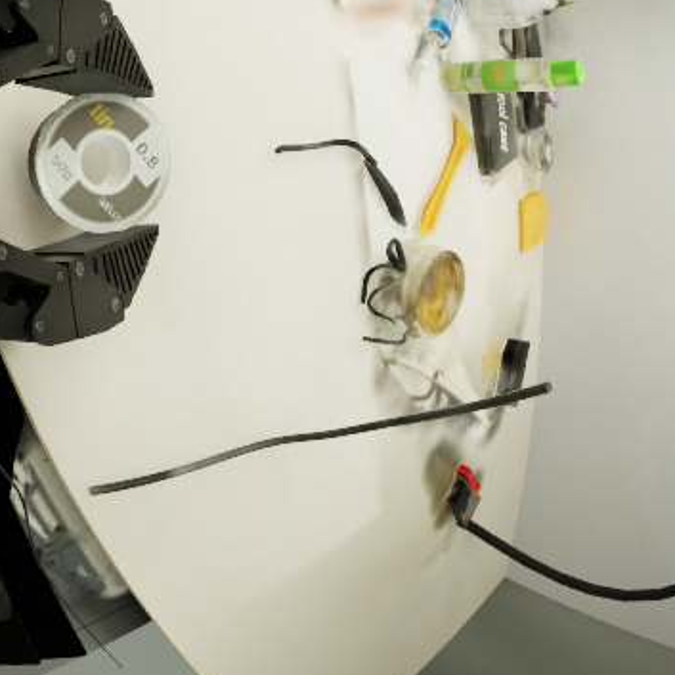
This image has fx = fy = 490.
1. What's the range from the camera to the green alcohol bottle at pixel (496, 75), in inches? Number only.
13.7
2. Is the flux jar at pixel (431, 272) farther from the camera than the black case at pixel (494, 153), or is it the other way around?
black case
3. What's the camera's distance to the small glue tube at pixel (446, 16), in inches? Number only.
13.6
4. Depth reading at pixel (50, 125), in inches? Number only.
5.6
